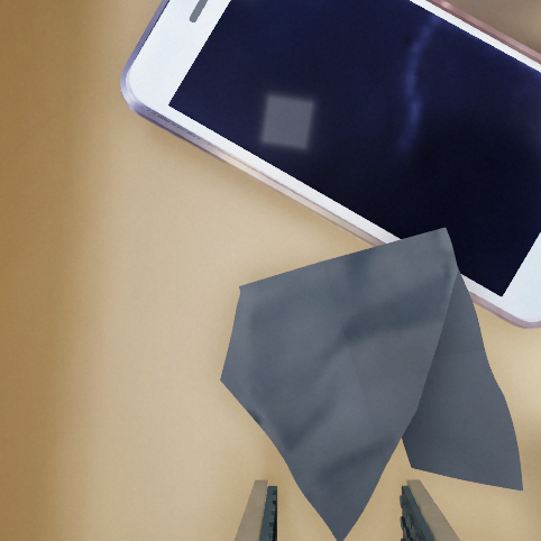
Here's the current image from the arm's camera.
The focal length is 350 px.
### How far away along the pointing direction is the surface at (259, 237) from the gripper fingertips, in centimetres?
1.0

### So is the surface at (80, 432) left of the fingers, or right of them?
left

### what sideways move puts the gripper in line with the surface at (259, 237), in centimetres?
2.7 left

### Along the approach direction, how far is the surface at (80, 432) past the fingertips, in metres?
0.010

